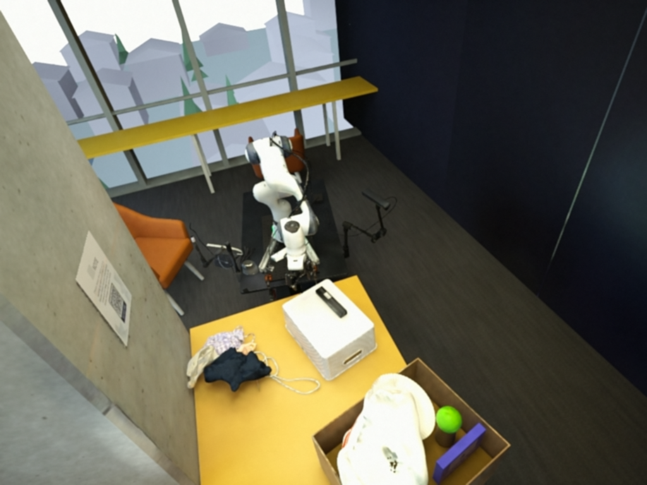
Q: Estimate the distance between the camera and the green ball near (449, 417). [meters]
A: 1.19
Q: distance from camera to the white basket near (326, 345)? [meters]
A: 1.60
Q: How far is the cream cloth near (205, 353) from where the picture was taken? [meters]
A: 1.67
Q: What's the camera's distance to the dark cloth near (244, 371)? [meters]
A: 1.61
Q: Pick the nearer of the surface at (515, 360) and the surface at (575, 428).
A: surface at (575, 428)
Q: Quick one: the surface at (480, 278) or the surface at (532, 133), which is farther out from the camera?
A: surface at (480, 278)
